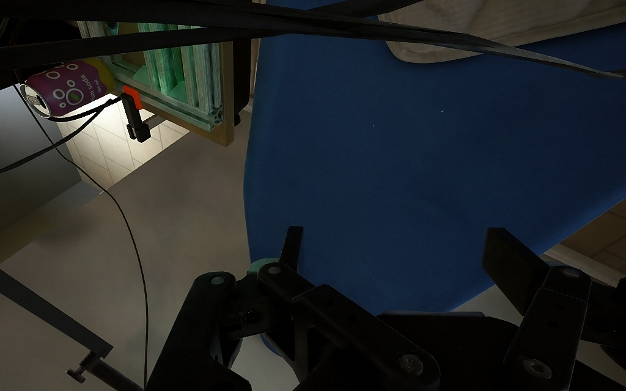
[request] How much distance separates the camera from the purple soda can seen at (77, 91)?
[reply] ~50.0 centimeters
[request] Could you tell me how far apart the purple soda can seen at (77, 91) and the point at (397, 326) really are?
[reply] ~59.1 centimeters
[request] How far into the scene is the point at (223, 336), counting from the camera?
[reply] ~11.1 centimeters
[request] From the camera, how far is the point at (397, 326)?
[reply] ~9.1 centimeters
[request] Distance of the point at (186, 103) from the lens?
[reply] ~51.9 centimeters
[request] The point at (586, 262) or the point at (496, 193), farther from camera?
[reply] the point at (586, 262)
[request] The point at (389, 259) and the point at (556, 328): which of them is farther from the lens?
[reply] the point at (389, 259)
[request] Measure how far the point at (186, 103) and the point at (586, 262) are from each other.
[reply] ~151.0 centimeters
